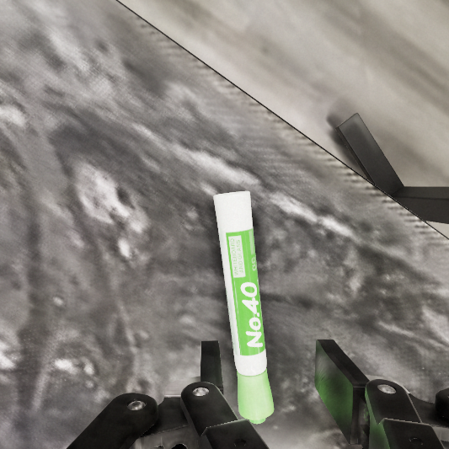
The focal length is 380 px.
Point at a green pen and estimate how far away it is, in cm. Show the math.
Location: (247, 351)
Edges: (231, 192), (251, 375)
Apparent size = sqrt((251 - 231)^2 + (375 - 192)^2) = 184 px
True size: about 9.2 cm
Distance = focal length * true size / apparent size = 380 * 9.2 / 184 = 19.0 cm
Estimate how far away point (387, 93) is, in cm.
117.1
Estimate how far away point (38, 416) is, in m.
0.21
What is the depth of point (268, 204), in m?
0.20
